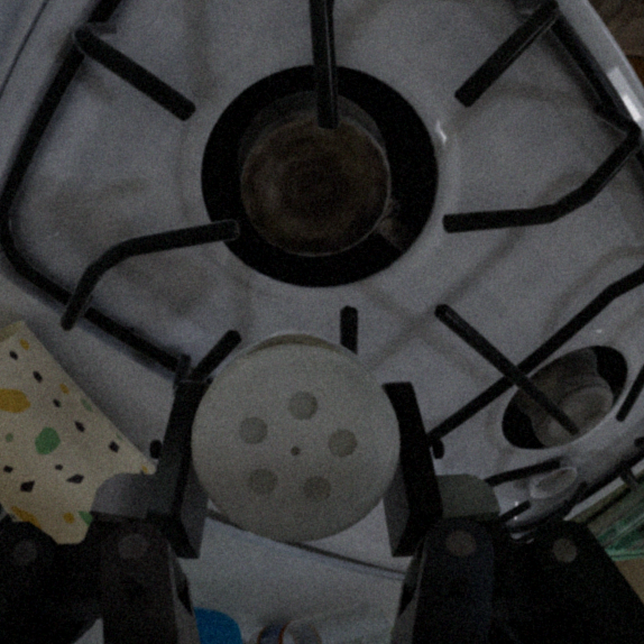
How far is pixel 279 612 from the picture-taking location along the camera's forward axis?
407 millimetres

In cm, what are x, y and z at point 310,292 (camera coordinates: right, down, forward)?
(-0.6, -1.4, 21.2)

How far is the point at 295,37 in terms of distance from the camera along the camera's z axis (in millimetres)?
146

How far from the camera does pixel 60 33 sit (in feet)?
0.377

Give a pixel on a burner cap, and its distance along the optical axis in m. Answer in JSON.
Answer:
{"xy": [343, 192], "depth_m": 0.170}

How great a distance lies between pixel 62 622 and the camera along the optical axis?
0.210ft

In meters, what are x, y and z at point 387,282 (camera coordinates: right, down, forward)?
(0.032, -0.019, 0.213)

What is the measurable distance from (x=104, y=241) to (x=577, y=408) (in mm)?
297

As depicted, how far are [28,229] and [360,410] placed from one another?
0.181 meters

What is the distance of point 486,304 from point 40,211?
0.747ft

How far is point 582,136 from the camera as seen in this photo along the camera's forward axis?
167 mm

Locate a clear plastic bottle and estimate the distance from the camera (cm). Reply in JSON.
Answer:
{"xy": [366, 623], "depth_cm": 36.5}

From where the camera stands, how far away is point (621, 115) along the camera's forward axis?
0.433 ft

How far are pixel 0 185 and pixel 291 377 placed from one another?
0.162 m

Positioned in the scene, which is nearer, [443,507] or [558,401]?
[443,507]

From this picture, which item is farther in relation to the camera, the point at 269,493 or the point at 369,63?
the point at 369,63

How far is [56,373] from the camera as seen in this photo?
179mm

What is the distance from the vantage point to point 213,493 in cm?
7.8
